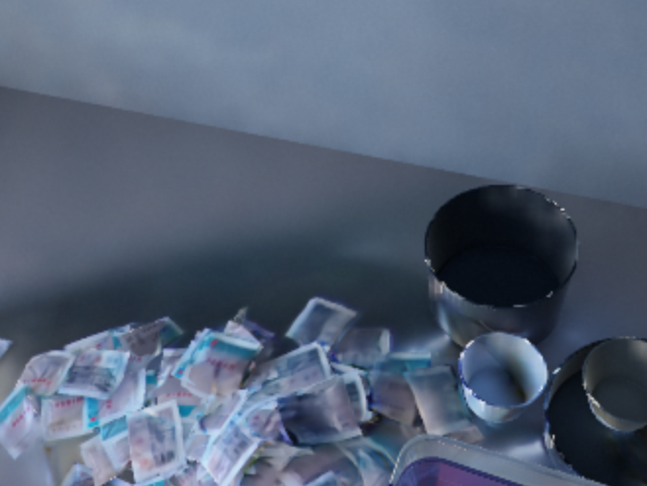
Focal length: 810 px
3D dist the packet near (321, 420) to the dark metallic canister near (498, 286) - 35.7 centimeters
estimated width of the dark metallic canister near (498, 286) - 21.5 centimeters
the dark metallic canister near (498, 286) depth (from camera) - 124.8 centimeters
